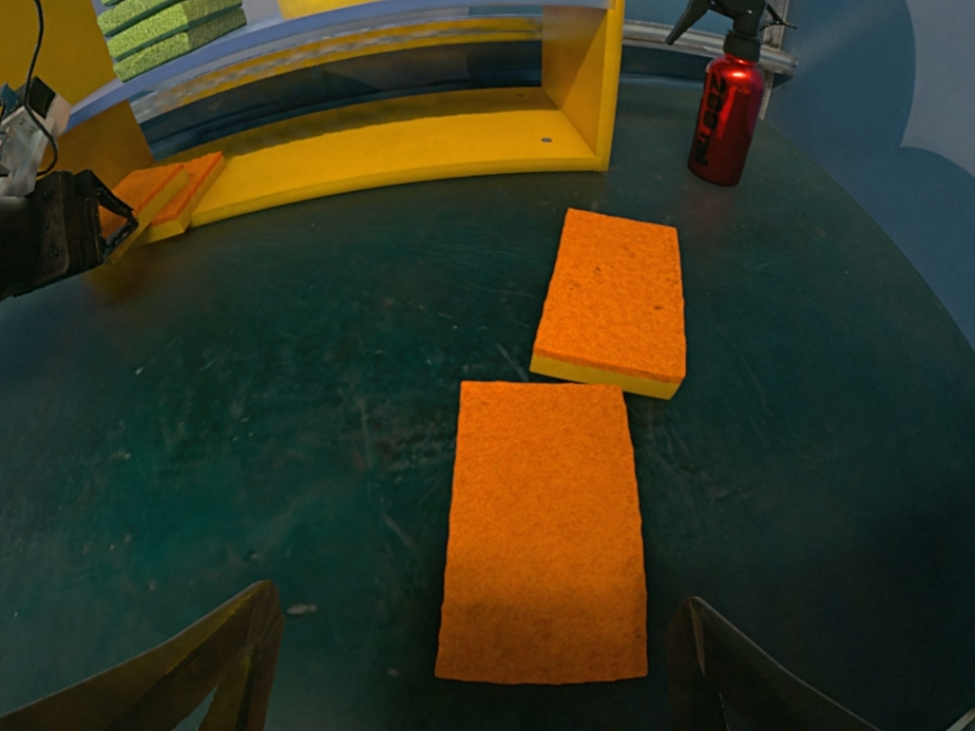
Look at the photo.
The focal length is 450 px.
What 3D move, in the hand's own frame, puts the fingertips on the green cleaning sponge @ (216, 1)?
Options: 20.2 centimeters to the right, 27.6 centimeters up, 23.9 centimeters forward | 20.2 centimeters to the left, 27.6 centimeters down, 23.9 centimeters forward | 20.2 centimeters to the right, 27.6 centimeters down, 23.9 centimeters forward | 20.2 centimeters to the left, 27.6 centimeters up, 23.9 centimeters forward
20.2 centimeters to the left, 27.6 centimeters up, 23.9 centimeters forward
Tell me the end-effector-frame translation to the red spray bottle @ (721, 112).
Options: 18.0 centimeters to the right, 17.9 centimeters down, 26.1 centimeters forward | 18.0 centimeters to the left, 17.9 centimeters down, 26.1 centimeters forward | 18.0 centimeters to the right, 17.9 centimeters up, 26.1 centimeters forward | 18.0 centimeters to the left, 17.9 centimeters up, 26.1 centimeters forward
18.0 centimeters to the right, 17.9 centimeters up, 26.1 centimeters forward
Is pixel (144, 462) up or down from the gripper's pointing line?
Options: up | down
down
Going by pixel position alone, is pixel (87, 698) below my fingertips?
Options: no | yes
yes
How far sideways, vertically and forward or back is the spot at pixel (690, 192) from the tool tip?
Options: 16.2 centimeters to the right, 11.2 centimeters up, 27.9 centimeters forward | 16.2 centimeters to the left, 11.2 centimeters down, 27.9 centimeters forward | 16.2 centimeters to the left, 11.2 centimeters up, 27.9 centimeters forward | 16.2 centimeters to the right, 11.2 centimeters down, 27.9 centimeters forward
16.2 centimeters to the right, 11.2 centimeters up, 27.9 centimeters forward
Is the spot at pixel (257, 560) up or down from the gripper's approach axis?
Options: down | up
down
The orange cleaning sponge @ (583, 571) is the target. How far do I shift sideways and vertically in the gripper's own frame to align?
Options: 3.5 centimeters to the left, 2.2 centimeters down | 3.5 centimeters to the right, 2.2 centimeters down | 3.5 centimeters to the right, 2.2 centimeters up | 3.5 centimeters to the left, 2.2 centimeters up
3.5 centimeters to the right, 2.2 centimeters down
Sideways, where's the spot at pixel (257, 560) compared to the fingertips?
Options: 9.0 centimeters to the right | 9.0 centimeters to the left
9.0 centimeters to the left
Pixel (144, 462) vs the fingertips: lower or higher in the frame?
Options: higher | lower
higher
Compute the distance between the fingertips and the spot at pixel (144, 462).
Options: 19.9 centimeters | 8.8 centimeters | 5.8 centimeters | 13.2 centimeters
19.9 centimeters
